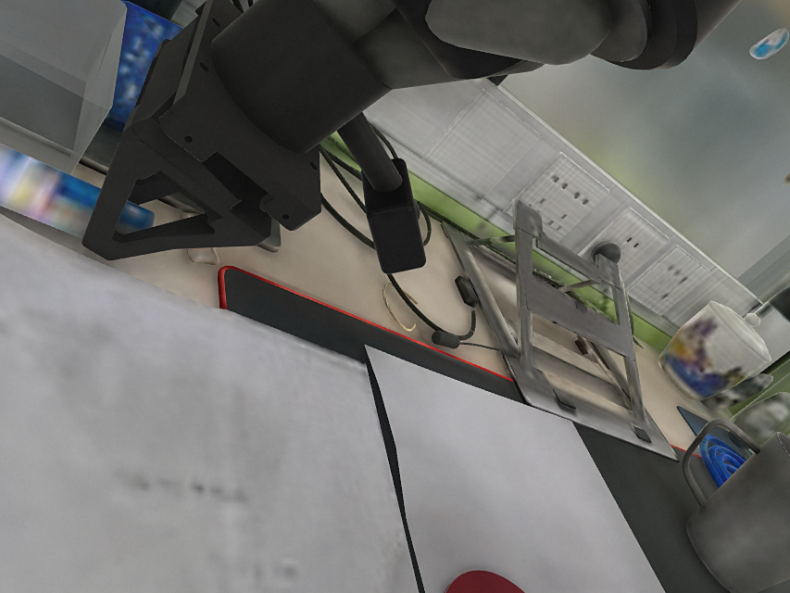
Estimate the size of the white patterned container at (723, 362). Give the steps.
True span ≈ 10.4 cm
Edge pixels: (678, 389), (735, 333)
Apparent span = √((735 − 678)² + (389 − 333)²) = 80 px
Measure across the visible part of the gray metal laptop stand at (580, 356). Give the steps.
True span ≈ 22.6 cm
Edge pixels: (512, 210), (620, 441)
Apparent span = √((620 − 512)² + (441 − 210)²) = 255 px
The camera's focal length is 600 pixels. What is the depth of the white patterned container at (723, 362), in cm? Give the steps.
Distance from the camera = focal length × true span ÷ apparent span = 600 × 10.4 ÷ 80 = 78.0 cm
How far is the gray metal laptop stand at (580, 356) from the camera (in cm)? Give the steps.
Distance from the camera = focal length × true span ÷ apparent span = 600 × 22.6 ÷ 255 = 53.2 cm
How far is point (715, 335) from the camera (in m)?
0.760
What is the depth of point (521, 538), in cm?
32.2
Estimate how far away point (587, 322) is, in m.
0.589
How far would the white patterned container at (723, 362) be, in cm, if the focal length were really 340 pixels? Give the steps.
Distance from the camera = focal length × true span ÷ apparent span = 340 × 10.4 ÷ 80 = 44.2 cm
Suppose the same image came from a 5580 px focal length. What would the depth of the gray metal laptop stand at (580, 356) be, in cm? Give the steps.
Distance from the camera = focal length × true span ÷ apparent span = 5580 × 22.6 ÷ 255 = 494.5 cm
